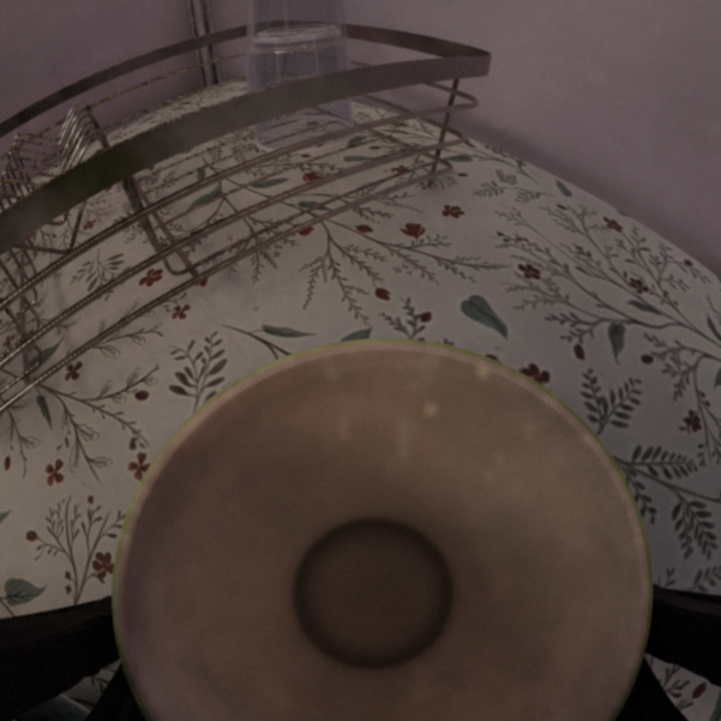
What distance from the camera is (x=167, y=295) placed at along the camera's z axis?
0.17 m

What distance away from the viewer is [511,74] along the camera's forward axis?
0.938 ft

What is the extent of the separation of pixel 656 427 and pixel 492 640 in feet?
0.50

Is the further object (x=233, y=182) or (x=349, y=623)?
(x=233, y=182)

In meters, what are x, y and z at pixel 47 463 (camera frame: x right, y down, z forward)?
(-0.163, 0.054, 0.151)

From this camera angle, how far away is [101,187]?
0.10 meters

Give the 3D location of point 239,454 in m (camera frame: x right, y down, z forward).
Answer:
(-0.023, 0.018, 0.070)

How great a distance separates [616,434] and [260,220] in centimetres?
25.7

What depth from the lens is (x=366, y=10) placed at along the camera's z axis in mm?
314

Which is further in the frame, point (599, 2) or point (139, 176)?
point (139, 176)

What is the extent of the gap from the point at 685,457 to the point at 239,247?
295mm

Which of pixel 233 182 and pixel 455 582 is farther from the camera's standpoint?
pixel 233 182

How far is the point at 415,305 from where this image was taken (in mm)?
208

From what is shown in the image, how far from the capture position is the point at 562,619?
5.8cm

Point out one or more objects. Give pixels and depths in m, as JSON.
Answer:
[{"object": "silver wire dish rack", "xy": [134, 157], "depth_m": 0.106}]

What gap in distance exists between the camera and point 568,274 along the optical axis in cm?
22.6

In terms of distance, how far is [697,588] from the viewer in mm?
113

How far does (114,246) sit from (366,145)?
0.780 ft
